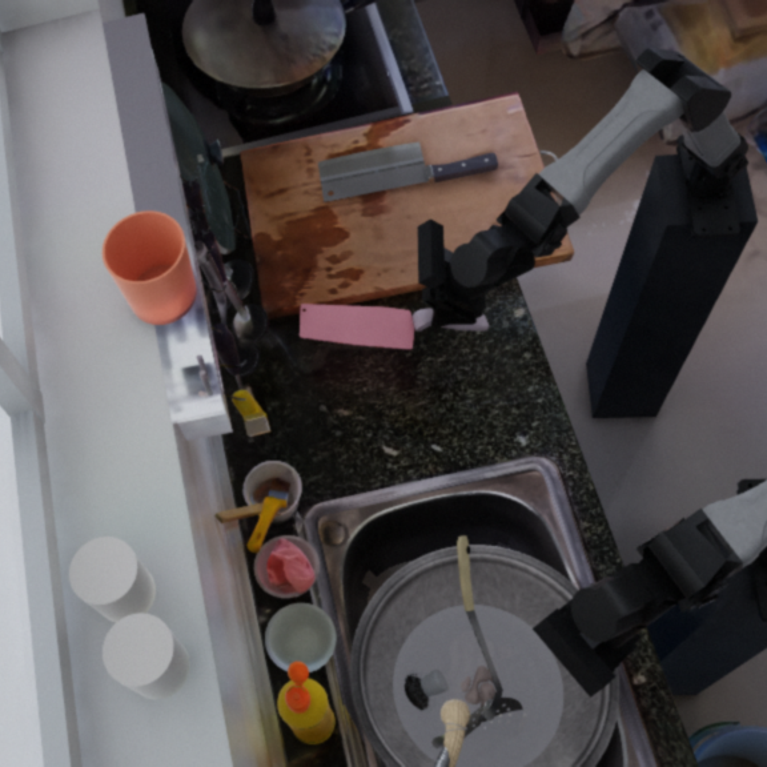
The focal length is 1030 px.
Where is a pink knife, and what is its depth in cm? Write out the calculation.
Position in the image: (370, 318)
Edges: (299, 323), (423, 329)
Span in the image = sqrt((423 - 299)**2 + (329 - 323)**2) = 124 px
True span ~ 18.7 cm
Depth = focal length * true span / span in the image = 1030 * 18.7 / 124 = 155.3 cm
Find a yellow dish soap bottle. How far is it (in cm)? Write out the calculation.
Position in the image: (318, 718)
Edges: (286, 721), (327, 701)
Span in the image = sqrt((327 - 286)**2 + (721 - 701)**2) = 46 px
True span ~ 5.3 cm
Depth = focal length * true span / span in the image = 1030 * 5.3 / 46 = 118.7 cm
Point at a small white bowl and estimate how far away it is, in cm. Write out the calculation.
Position in the image: (302, 630)
Edges: (264, 637), (336, 637)
Span in the image = 336 - 264 = 72 px
True span ~ 9.8 cm
Depth = focal length * true span / span in the image = 1030 * 9.8 / 72 = 140.2 cm
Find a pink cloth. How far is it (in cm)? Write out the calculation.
Position in the image: (294, 567)
Edges: (290, 542), (290, 592)
Span in the image = 592 - 542 = 50 px
True span ~ 6.9 cm
Depth = focal length * true span / span in the image = 1030 * 6.9 / 50 = 142.1 cm
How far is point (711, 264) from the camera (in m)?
1.761
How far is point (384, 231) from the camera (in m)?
1.686
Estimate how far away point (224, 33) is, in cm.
174.4
